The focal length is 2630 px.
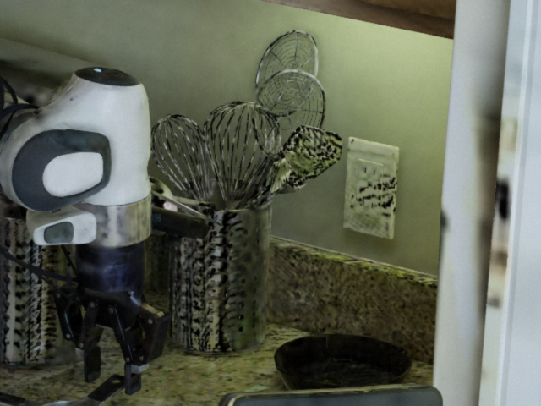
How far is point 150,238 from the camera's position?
3.263 meters

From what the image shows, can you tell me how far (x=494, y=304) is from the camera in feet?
7.561

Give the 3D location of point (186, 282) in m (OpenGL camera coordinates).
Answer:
(-0.098, -0.092, -3.076)

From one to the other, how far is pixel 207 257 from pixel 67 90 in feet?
1.386

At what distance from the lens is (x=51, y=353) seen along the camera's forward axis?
3.026 metres

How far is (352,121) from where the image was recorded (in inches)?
122.08

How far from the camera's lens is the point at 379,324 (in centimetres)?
311.7

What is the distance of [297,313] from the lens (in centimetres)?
317.5

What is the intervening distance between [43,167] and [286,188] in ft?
1.634

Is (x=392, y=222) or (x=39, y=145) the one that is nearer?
(x=39, y=145)

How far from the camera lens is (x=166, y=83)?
323.0 cm

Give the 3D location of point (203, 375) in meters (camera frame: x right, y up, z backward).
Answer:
(-0.077, -0.199, -3.028)

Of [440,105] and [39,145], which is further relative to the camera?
[440,105]

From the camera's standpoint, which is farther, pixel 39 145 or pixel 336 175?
pixel 336 175

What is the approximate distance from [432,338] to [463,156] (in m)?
0.809

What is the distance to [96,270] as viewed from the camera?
2761 mm

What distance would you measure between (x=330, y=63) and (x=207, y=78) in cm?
17.7
